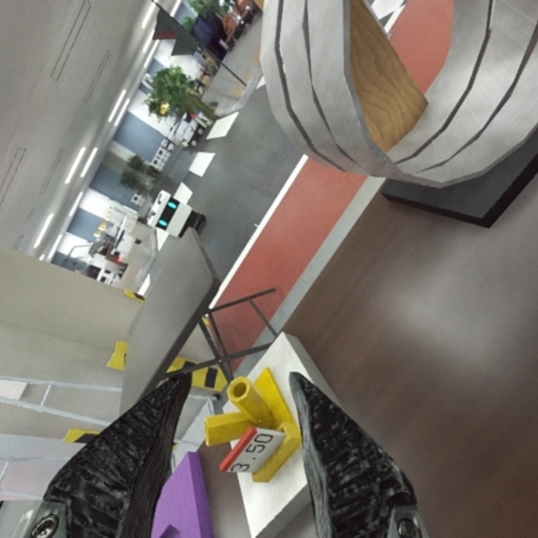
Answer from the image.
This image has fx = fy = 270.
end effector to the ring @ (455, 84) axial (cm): 14.8
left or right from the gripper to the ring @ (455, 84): right
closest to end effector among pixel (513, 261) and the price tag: price tag
